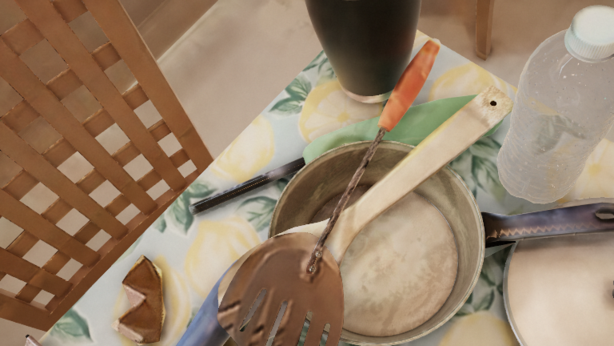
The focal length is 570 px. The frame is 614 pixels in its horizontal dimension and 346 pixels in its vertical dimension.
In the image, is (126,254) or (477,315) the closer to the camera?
(477,315)

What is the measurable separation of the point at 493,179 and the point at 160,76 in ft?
1.290

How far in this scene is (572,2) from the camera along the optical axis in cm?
144.7

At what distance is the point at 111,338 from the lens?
0.479m

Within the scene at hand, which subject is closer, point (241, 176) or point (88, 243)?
point (241, 176)

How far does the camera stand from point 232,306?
40.5 centimetres

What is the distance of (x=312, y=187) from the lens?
0.474 meters

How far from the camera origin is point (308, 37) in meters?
1.545

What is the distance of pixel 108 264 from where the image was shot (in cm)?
79.9

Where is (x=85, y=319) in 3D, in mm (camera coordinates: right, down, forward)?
(-191, 126, 491)

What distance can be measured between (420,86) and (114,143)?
3.954ft

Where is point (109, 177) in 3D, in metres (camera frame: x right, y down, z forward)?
(-0.249, 0.006, 0.718)

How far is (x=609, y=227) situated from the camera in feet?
1.300

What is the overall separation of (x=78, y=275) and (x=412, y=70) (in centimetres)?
55.7

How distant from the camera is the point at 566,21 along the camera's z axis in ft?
4.681

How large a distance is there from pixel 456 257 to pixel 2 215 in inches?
19.79
